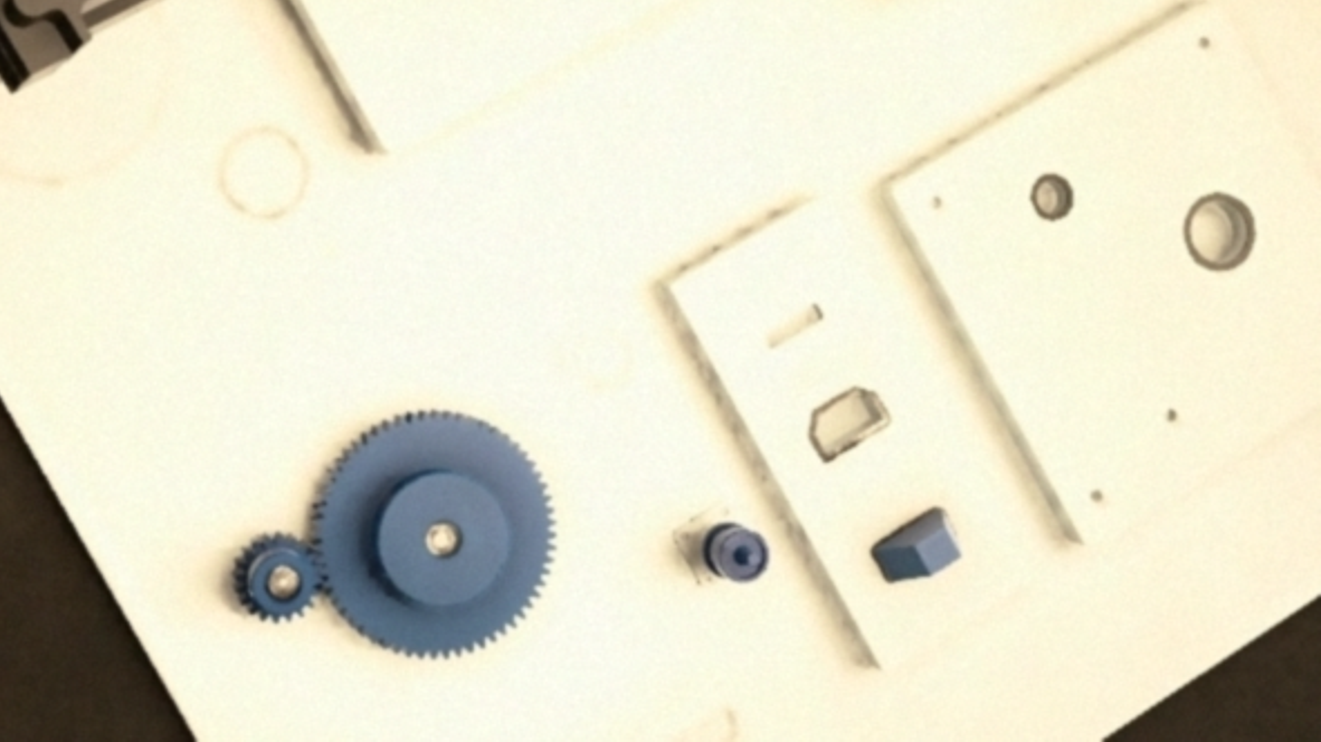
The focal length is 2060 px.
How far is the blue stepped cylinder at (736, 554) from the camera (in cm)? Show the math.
Physical span ≈ 1.8 cm
Edges: (704, 538), (766, 569)
Span in the image = sqrt((766 - 704)^2 + (569 - 538)^2) = 69 px
Distance = focal length * physical span / span in the image = 2060 * 1.8 / 69 = 53.7 cm
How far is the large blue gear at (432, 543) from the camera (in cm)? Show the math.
Physical span ≈ 6.2 cm
Edges: (432, 409), (432, 659)
Span in the image = 659 - 409 = 250 px
Distance = focal length * physical span / span in the image = 2060 * 6.2 / 250 = 51.1 cm
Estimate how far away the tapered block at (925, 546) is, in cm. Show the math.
Physical span ≈ 2.0 cm
Edges: (885, 570), (953, 531)
Span in the image = sqrt((953 - 885)^2 + (570 - 531)^2) = 78 px
Distance = focal length * physical span / span in the image = 2060 * 2.0 / 78 = 52.8 cm
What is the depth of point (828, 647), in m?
0.55
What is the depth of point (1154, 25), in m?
0.57
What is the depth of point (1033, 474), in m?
0.56
